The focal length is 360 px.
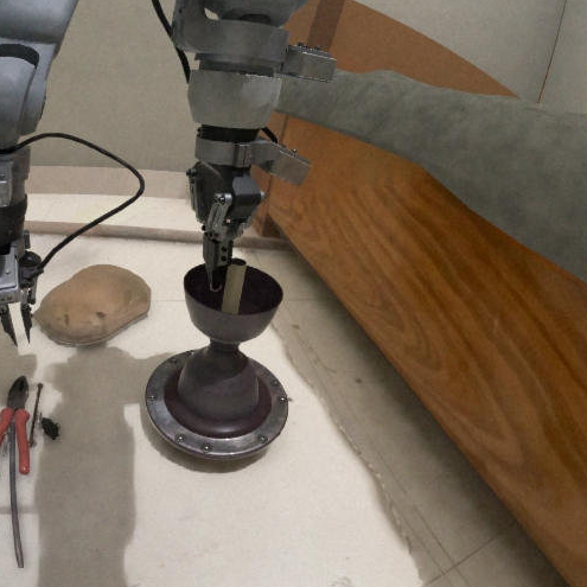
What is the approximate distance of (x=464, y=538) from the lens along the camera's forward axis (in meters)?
0.371

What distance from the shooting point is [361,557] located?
34.0cm

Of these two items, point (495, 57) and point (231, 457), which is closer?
point (231, 457)

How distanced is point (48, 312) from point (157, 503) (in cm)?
39.8

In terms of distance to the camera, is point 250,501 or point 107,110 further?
point 107,110

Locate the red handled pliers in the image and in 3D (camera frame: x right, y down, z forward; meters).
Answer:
[18,404], at (-0.390, 0.155, 0.382)

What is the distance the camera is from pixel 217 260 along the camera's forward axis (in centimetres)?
33.4

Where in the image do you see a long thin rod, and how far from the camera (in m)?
(17, 533), 0.245 m

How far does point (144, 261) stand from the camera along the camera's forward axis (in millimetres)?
816

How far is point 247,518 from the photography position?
0.364m

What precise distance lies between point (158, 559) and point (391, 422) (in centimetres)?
41.5

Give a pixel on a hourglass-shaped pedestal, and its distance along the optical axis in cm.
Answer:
(237,434), 41.2 cm

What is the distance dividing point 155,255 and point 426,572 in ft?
2.808

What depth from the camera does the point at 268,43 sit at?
0.215 m

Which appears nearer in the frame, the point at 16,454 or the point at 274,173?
the point at 274,173

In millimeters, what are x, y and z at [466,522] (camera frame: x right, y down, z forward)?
(243, 332, 396)

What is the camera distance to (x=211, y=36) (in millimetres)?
206

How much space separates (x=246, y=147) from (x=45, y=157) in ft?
3.817

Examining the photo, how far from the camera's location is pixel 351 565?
1.085 feet

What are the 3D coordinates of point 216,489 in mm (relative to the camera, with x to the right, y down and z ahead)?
(-99, 242, 390)
